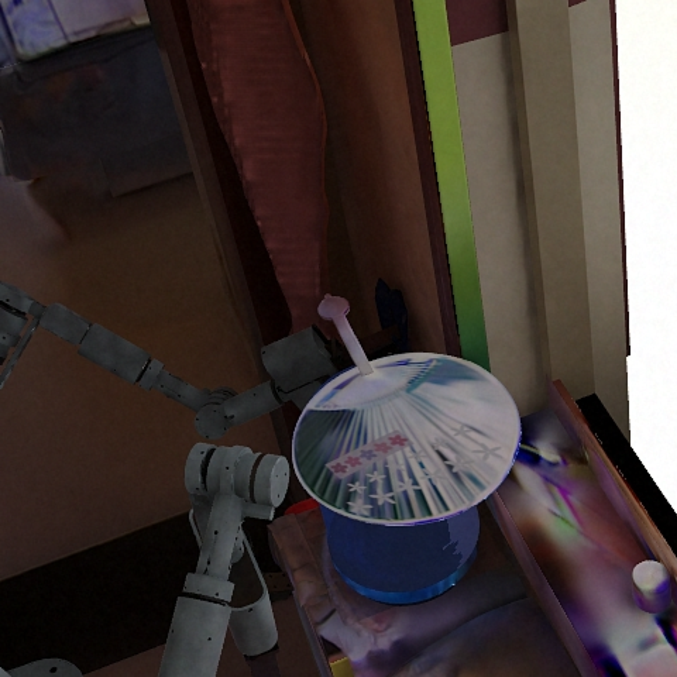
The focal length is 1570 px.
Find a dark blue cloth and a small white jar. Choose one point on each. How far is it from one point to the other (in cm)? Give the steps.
Dark blue cloth: at (392, 301), depth ≈ 229.5 cm
Small white jar: at (656, 588), depth ≈ 179.9 cm
Offset in the image plane ≈ 46.7 cm
Depth offset = 229.5 − 179.9 = 49.6 cm
Total distance = √(offset in the image plane² + depth offset²) = √(46.7² + 49.6²) = 68.1 cm
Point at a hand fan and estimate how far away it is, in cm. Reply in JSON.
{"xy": [459, 437], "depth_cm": 188.0}
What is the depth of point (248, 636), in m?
1.634
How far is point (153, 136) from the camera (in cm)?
398.5
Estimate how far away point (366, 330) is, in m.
2.735
